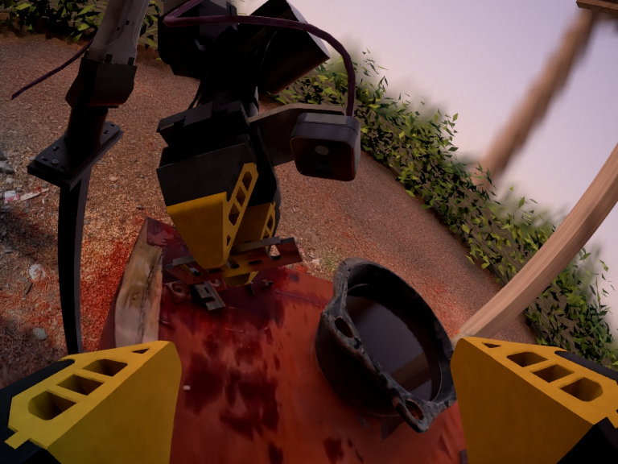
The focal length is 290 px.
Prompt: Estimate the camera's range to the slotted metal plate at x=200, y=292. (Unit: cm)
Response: 32.4 cm

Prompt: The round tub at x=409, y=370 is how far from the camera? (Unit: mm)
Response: 343 mm

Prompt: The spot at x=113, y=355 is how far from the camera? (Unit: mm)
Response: 65 mm

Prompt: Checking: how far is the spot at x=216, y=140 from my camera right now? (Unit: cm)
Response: 16.9 cm

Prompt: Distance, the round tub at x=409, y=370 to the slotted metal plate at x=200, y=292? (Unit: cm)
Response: 28.3 cm

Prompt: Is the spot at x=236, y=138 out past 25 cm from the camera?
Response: Nope

